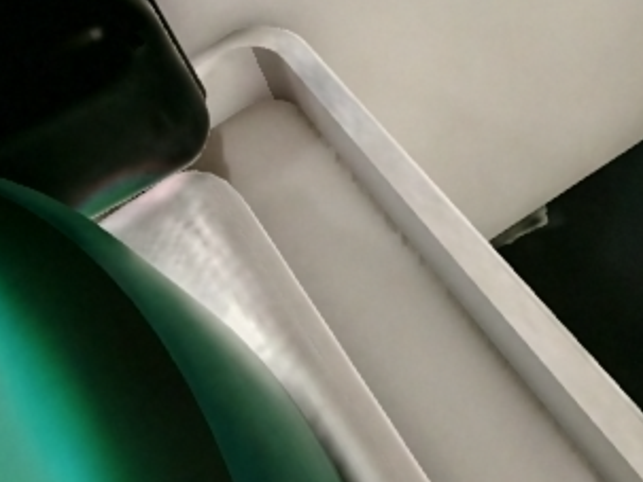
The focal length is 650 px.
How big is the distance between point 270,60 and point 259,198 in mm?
57

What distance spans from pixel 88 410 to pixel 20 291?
3.6 cm

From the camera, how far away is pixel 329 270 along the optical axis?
0.795 ft

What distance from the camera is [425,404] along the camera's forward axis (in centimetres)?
20.4

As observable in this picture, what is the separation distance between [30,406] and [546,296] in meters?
0.392

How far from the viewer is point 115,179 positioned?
228 mm

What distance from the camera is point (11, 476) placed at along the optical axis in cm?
12.0

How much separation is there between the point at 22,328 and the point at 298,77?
156mm

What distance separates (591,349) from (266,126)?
0.896 feet

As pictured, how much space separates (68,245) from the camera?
148mm

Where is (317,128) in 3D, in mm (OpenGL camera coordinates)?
(-1, 47, -281)

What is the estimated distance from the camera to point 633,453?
0.152 meters

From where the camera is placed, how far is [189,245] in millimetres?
207

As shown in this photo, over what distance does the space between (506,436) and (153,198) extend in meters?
0.137

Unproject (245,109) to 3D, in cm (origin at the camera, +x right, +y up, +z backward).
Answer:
(-3.3, 5.8, -30.0)

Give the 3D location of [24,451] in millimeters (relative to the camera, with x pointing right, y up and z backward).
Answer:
(-54, -39, -122)

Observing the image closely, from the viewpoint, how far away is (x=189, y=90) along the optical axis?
22.6cm

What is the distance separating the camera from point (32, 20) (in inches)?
7.92
